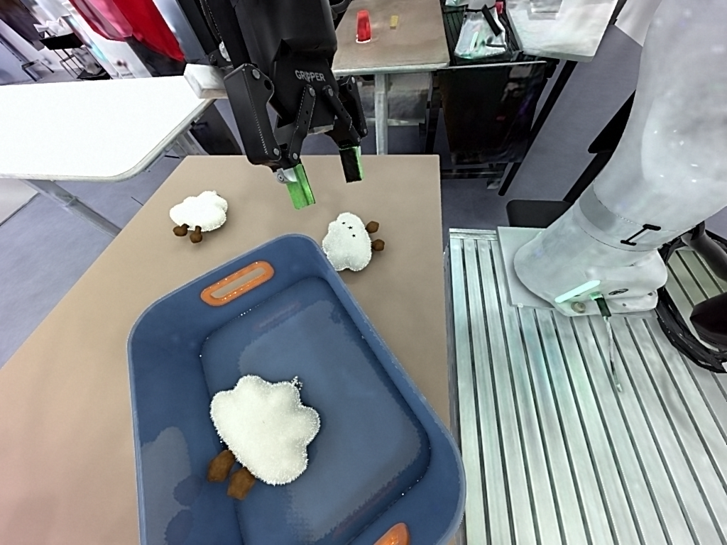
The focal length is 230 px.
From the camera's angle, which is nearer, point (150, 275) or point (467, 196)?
point (150, 275)

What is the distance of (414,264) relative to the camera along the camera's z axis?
1.108 ft

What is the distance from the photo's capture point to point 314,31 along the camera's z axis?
0.549 feet

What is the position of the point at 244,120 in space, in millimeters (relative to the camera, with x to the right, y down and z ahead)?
(-88, -112, 167)

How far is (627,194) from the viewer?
0.852 feet

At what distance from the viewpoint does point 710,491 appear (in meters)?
0.293

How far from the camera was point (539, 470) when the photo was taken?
1.042 feet

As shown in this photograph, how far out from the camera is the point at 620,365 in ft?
1.223

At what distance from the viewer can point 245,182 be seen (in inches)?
18.89

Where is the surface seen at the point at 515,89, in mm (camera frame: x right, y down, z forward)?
(651, -781, 966)

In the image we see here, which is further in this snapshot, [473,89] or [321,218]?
[473,89]

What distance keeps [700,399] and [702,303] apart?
0.233 metres

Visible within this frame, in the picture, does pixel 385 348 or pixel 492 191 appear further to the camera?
pixel 492 191

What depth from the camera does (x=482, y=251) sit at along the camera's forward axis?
1.663ft

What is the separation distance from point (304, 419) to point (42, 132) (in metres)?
1.272

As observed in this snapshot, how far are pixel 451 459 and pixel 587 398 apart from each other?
1.172 feet

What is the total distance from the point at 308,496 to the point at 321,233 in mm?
327
